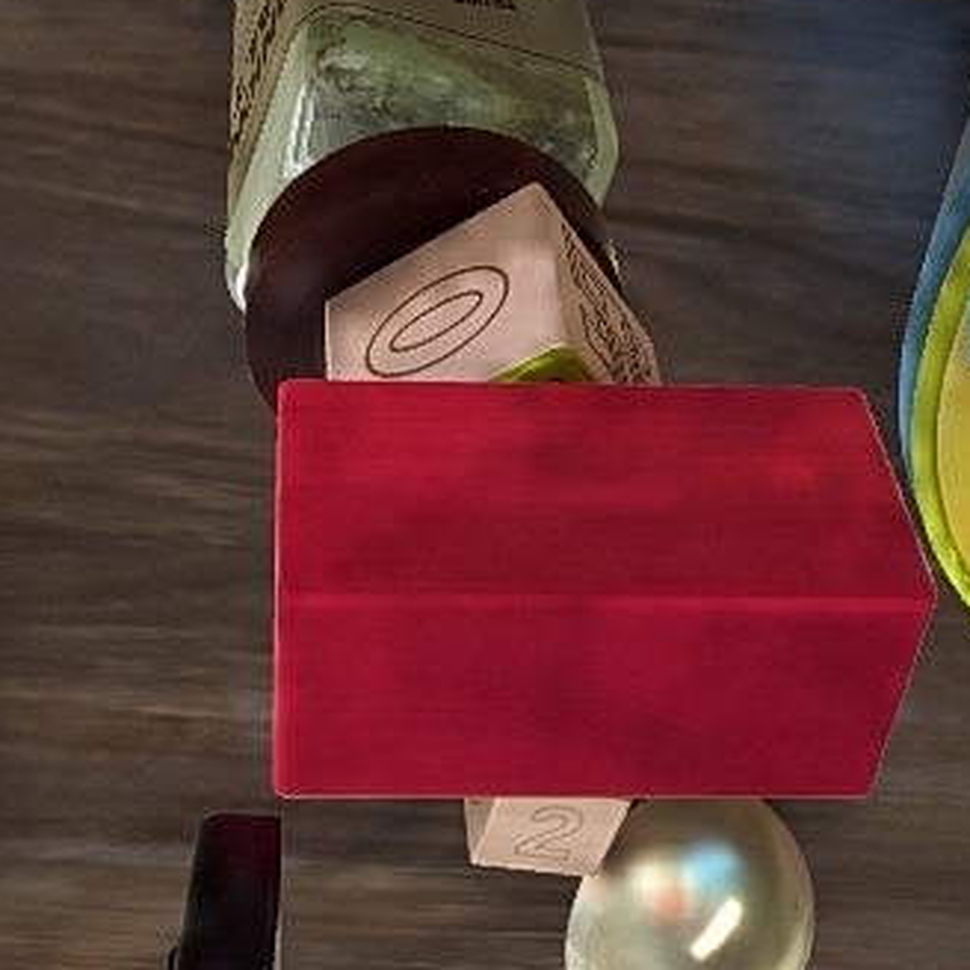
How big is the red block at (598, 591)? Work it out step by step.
Actual size ~ 5.8 cm
Endpoints: (275, 588), (937, 595)
Apparent size = sqrt((937 - 275)**2 + (595 - 588)**2) = 662 px
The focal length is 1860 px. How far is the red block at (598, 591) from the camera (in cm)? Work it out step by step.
Depth = focal length * actual size / apparent size = 1860 * 5.8 / 662 = 16.3 cm
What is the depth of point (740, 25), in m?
0.315
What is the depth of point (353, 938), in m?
0.481
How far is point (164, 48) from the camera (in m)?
0.314
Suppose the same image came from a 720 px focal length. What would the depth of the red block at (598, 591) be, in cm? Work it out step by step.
Depth = focal length * actual size / apparent size = 720 * 5.8 / 662 = 6.3 cm
